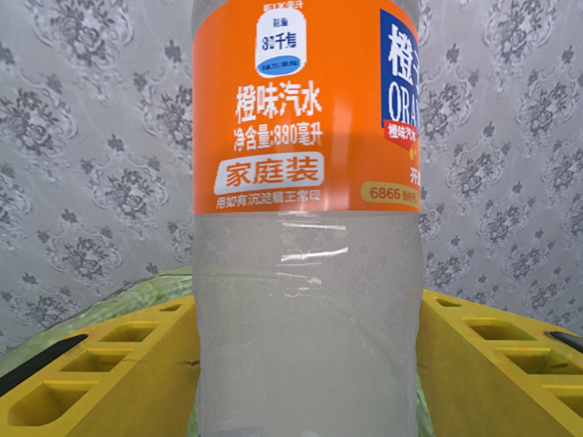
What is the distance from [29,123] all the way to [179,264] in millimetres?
168

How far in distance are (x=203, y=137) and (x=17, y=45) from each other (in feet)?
0.77

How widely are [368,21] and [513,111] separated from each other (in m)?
0.30

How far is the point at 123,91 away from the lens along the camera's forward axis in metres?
0.22

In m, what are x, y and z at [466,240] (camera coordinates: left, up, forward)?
(-0.212, -0.027, 0.339)

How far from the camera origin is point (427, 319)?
7.9 centimetres

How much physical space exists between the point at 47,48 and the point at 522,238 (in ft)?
1.67

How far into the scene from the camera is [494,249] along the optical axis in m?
0.35

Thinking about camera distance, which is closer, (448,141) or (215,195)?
(215,195)

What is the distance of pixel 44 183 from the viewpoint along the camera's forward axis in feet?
0.79

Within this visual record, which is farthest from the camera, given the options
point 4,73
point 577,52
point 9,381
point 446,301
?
point 577,52

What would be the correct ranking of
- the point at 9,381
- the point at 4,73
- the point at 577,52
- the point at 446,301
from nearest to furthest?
1. the point at 9,381
2. the point at 446,301
3. the point at 4,73
4. the point at 577,52

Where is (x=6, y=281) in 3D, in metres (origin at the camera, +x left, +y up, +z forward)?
(0.281, -0.062, 0.276)

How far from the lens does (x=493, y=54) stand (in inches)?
9.68

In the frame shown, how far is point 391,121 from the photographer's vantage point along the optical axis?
64 mm

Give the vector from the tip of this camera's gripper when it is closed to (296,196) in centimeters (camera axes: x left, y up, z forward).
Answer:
(0.4, 3.5, -3.9)

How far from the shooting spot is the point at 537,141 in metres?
0.29

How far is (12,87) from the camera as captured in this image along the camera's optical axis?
0.21m

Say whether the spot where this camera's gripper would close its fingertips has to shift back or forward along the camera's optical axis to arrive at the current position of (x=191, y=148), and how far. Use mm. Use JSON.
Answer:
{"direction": "forward", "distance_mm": 147}

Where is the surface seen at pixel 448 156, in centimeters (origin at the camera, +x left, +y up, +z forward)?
(-15.9, 6.3, 28.4)

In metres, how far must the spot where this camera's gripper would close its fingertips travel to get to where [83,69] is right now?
0.24

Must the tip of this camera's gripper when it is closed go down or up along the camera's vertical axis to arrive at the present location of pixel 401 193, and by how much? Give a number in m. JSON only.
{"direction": "up", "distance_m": 0.036}

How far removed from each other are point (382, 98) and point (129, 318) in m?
0.09

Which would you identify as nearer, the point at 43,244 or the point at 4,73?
the point at 4,73

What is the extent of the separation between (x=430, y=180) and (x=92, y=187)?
32.5cm

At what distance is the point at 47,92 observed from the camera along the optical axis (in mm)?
212

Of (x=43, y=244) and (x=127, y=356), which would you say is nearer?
(x=127, y=356)
